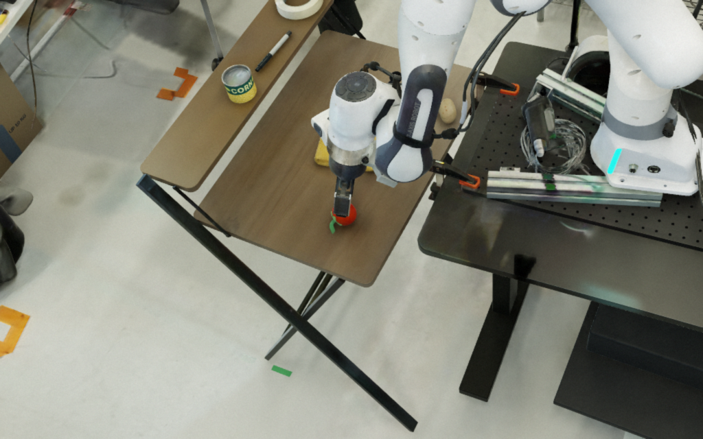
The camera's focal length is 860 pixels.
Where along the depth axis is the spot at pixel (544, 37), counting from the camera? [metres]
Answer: 3.05
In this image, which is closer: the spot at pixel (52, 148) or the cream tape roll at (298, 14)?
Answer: cream tape roll at (298, 14)
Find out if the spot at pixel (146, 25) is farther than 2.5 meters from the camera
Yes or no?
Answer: Yes.
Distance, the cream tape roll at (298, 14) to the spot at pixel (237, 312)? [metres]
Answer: 0.97
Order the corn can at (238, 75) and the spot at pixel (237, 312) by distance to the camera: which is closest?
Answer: corn can at (238, 75)
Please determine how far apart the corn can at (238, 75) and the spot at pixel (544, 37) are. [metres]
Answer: 1.53
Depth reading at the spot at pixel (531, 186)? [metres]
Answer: 1.68
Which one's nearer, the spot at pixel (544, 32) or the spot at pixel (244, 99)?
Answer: spot at pixel (244, 99)
